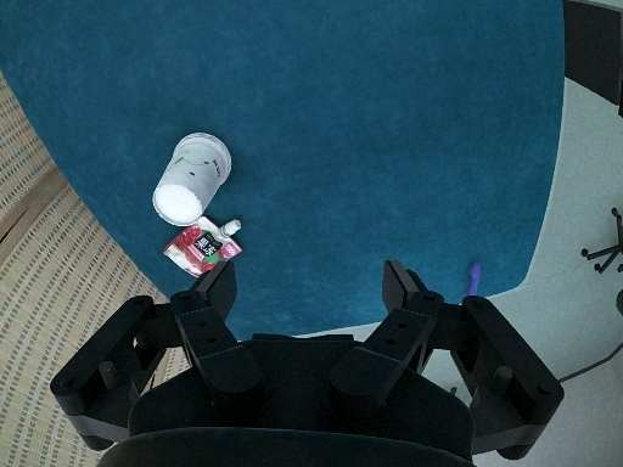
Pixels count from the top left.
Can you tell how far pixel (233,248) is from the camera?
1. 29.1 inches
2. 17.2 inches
2

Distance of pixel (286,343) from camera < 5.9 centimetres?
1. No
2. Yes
1

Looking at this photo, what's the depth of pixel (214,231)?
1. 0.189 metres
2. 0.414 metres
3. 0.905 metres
2

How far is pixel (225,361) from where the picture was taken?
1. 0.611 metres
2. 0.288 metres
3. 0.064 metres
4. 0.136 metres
3

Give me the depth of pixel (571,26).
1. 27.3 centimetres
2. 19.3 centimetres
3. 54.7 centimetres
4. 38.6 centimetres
1

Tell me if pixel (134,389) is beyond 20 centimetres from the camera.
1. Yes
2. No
2

